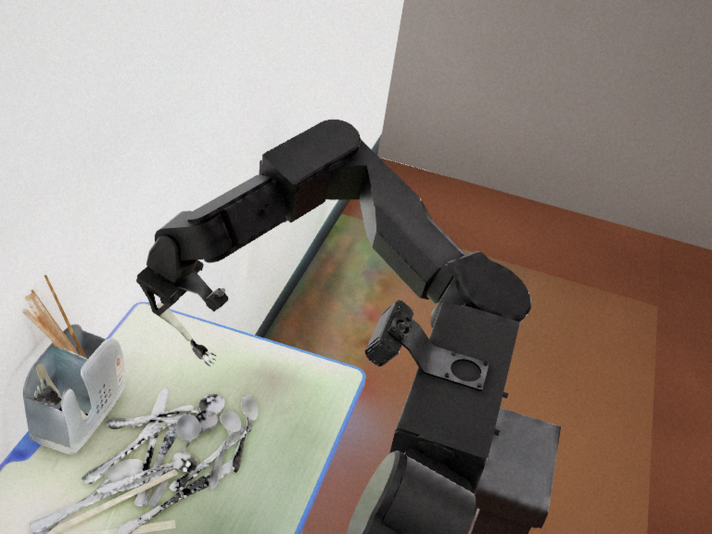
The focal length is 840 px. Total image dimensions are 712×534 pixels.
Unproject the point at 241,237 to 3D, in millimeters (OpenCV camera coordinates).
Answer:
(-177, -45, 1289)

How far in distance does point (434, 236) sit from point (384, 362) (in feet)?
1.006

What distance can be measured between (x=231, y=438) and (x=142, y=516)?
0.207 metres

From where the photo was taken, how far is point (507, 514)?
42.89 inches

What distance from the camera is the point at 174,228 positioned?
1.268 m

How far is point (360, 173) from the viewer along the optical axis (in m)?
1.373

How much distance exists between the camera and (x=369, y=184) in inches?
52.96

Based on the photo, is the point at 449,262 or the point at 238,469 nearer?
the point at 449,262

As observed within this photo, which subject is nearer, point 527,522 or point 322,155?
point 527,522

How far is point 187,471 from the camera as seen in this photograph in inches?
53.56

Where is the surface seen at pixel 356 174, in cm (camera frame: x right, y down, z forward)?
(0.1, -15.2, 137.4)

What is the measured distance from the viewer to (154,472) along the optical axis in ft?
4.402

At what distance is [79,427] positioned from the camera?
1333 millimetres

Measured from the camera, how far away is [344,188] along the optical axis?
1.398 m

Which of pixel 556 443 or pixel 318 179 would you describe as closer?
pixel 556 443

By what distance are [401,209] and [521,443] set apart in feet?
1.325

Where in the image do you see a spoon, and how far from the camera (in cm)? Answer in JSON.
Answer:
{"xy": [231, 426], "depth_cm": 145.0}

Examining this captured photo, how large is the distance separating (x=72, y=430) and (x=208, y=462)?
22.2 cm

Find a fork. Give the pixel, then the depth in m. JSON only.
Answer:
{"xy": [200, 349], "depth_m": 1.443}
